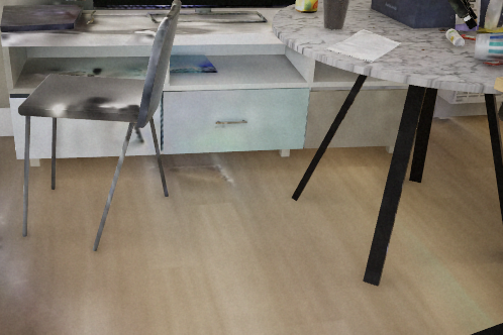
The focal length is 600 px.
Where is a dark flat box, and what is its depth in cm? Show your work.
Pixel: (62, 14)
Endpoints: (1, 18), (79, 18)
Span in the image = 79 − 1 = 78 px
Actual span ≈ 29.7 cm
Distance from the camera = focal length × actual span / span in the image = 600 × 29.7 / 78 = 228.5 cm
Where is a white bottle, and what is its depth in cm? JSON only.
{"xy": [496, 9], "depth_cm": 191.1}
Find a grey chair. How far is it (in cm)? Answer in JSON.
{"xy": [112, 95], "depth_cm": 203.4}
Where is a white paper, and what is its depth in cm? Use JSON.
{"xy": [356, 45], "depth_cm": 173.4}
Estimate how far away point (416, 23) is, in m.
1.931
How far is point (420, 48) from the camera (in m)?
1.739
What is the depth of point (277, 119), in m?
2.524
